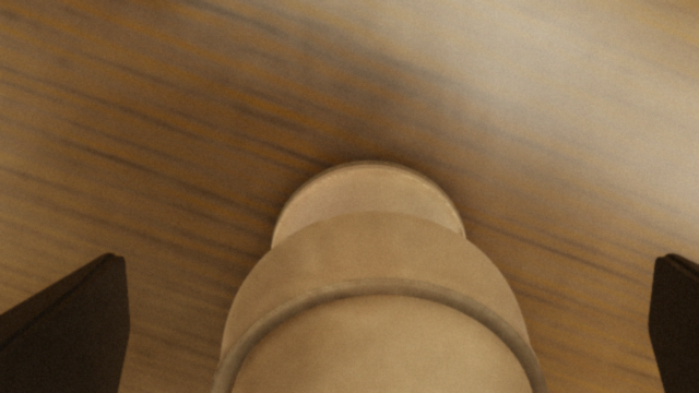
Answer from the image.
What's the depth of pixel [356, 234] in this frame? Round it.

9 centimetres

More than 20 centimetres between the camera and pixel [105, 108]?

No

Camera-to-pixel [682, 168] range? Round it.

13 centimetres

